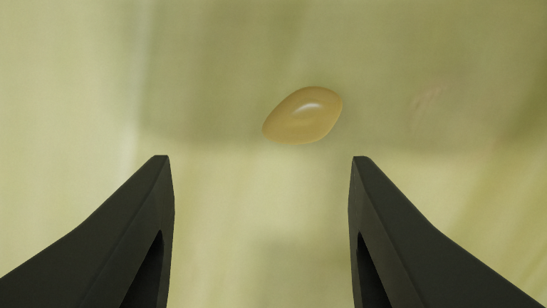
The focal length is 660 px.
**Question:** the brown gemstone, width
[1] 0.9 centimetres
[2] 1.9 centimetres
**Answer:** 2

**Question:** distance camera the brown gemstone
[1] 33.7 centimetres
[2] 16.1 centimetres
**Answer:** 2

